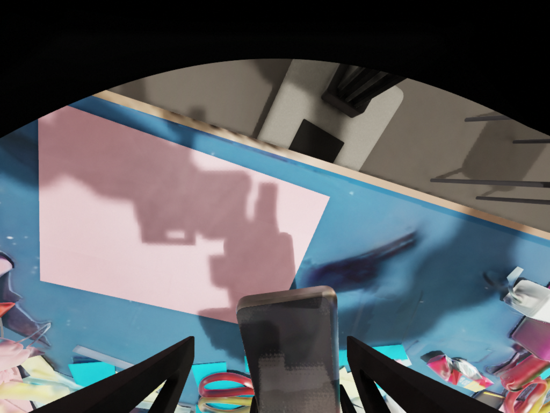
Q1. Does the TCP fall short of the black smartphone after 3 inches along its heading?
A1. no

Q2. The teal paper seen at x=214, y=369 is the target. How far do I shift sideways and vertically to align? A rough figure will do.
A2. Move 4 inches to the left and 7 inches down to align with the teal paper seen at x=214, y=369.

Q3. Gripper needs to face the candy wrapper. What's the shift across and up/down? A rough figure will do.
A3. Shift 12 inches to the right and 7 inches down.

